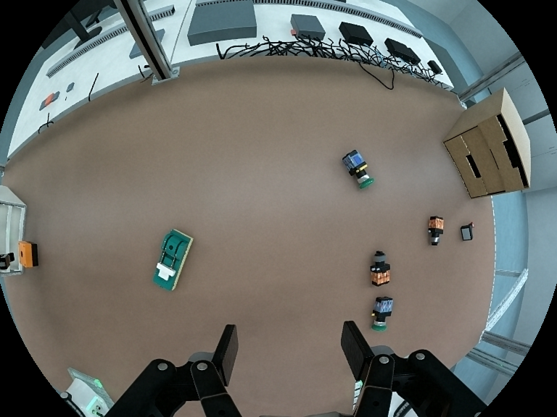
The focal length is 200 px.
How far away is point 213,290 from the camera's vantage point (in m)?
0.37

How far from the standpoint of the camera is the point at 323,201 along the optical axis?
0.41 m

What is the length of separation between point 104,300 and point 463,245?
1080 mm

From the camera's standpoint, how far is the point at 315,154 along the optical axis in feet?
1.38

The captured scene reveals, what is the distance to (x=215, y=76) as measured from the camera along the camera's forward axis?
41.9 centimetres

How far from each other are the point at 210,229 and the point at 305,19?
71.4 centimetres

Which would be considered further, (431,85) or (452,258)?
(431,85)

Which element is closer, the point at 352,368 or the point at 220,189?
the point at 352,368

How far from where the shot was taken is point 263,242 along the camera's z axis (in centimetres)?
39.1

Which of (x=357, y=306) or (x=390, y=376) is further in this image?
(x=357, y=306)

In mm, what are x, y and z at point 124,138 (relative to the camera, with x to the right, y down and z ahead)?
(-393, -178, 378)

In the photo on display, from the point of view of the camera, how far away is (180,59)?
1.399 ft

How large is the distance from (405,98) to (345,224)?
1.577ft

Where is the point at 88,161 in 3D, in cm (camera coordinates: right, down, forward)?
(-52.7, -13.2, 35.9)

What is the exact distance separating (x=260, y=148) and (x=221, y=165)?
0.296 ft

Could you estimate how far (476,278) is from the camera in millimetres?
455

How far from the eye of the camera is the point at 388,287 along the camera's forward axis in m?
0.41
